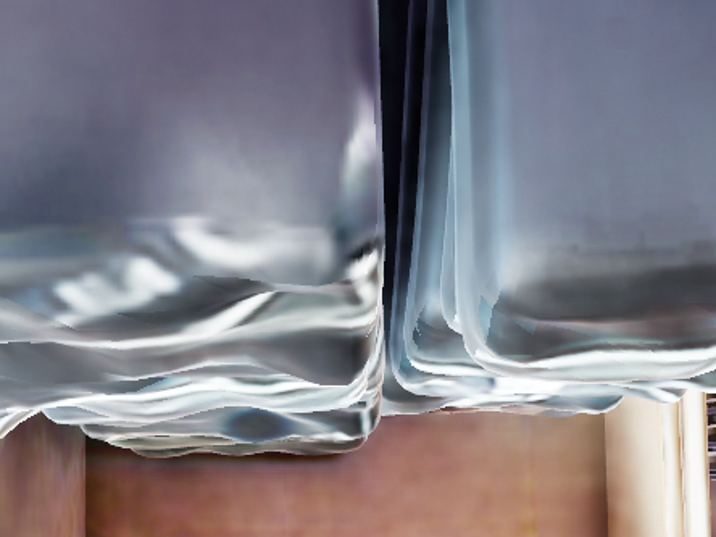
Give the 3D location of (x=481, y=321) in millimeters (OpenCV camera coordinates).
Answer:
(15, 7, 151)

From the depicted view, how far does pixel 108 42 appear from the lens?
13.1 cm

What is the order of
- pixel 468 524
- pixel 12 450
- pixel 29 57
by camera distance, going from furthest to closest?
pixel 468 524, pixel 12 450, pixel 29 57

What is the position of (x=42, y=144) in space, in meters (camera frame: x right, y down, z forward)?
(-0.034, -0.013, 0.130)

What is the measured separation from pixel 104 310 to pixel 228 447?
0.748 feet

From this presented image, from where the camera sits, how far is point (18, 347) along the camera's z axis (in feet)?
0.486

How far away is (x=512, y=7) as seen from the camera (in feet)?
0.465

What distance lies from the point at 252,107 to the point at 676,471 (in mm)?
220

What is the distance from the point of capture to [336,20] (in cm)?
13.3

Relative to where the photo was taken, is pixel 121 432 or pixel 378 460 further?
pixel 378 460

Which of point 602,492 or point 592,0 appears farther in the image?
point 602,492

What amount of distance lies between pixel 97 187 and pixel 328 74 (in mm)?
28

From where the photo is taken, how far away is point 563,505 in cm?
37.0

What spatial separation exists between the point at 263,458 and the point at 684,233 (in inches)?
9.70

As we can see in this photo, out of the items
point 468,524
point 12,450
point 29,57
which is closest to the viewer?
point 29,57

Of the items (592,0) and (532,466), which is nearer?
(592,0)

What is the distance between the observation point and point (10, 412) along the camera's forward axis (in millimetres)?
213

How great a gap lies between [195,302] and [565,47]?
5.2 cm

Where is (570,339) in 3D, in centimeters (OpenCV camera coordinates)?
(2.7, 0.9, 15.3)

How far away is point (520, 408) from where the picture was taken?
1.198 ft

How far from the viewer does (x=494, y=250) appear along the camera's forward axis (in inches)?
5.62

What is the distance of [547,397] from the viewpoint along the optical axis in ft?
1.076
